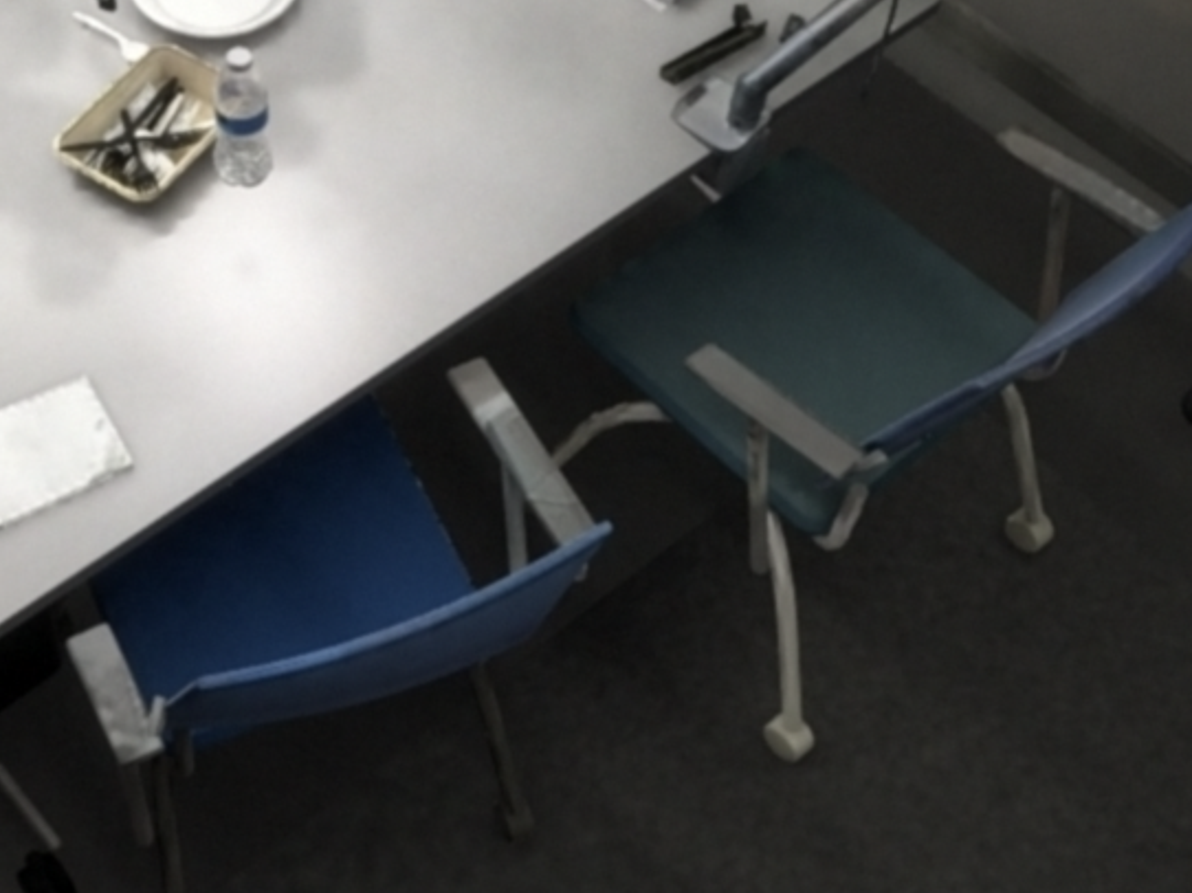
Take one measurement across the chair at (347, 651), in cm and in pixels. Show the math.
True size ~ 51.3 cm
Edge pixels: (107, 739), (586, 565)
Apparent size = sqrt((586 - 107)**2 + (739 - 565)**2) = 510 px
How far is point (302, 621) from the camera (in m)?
2.42
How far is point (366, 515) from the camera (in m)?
2.51
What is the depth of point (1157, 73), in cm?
317.2
